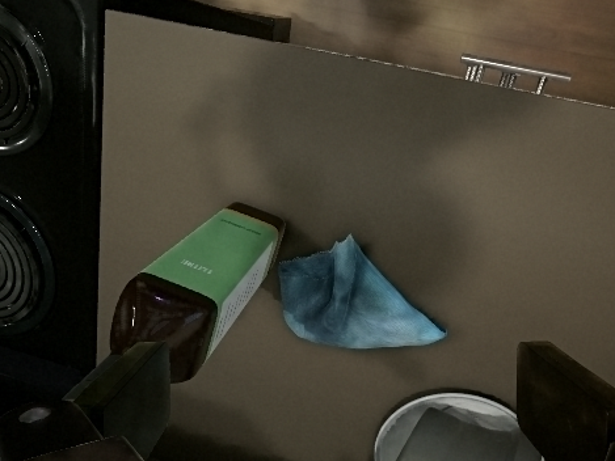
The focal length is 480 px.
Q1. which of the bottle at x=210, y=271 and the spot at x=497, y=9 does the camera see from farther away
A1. the spot at x=497, y=9

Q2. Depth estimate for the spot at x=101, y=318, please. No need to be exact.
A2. 68 cm

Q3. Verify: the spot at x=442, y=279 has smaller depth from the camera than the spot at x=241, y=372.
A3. yes

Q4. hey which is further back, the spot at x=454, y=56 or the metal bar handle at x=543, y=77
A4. the spot at x=454, y=56

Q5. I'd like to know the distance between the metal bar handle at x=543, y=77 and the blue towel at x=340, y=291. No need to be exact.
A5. 35 cm

